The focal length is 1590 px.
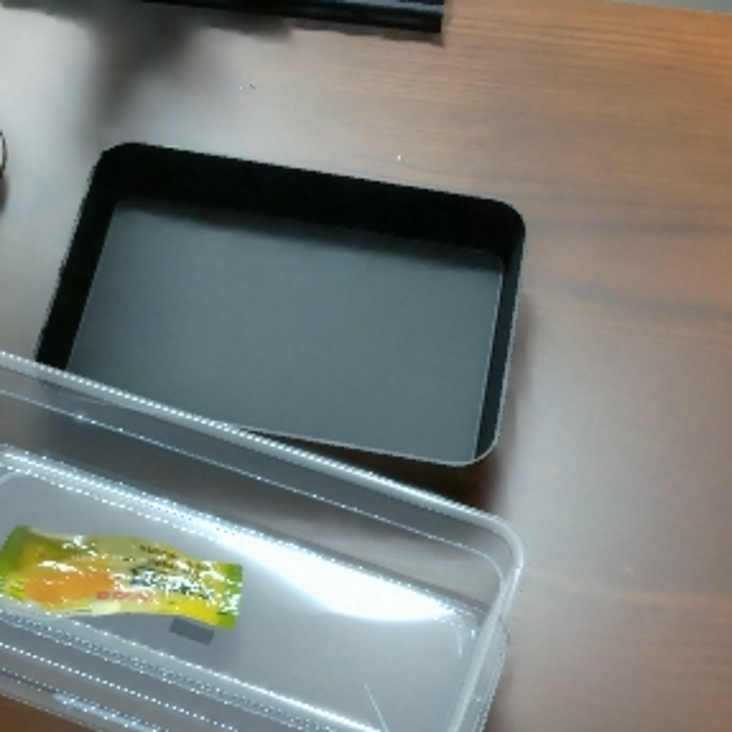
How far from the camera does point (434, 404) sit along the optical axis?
0.946 m

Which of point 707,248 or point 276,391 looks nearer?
point 276,391

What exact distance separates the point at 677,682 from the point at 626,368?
7.79 inches

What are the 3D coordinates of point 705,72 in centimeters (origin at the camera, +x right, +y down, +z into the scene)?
(22.6, -19.5, 109.2)

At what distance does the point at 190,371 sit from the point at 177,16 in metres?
0.283

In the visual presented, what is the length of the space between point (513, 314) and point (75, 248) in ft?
0.859

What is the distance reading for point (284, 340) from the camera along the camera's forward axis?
3.160 feet

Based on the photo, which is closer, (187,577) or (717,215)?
(187,577)

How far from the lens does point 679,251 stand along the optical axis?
1.016 meters

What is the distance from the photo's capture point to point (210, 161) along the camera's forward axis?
984 millimetres

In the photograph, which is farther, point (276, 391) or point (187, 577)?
point (276, 391)

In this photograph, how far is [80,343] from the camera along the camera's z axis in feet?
3.132

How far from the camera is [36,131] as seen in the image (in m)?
1.039

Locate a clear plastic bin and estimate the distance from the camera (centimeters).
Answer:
(292, 677), 84.9 centimeters

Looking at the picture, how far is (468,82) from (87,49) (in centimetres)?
25.6

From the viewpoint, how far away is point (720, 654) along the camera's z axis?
87.8 centimetres

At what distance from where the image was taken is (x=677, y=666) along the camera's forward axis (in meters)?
0.873

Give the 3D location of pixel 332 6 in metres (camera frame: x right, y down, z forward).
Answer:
(-0.023, -0.241, 1.086)
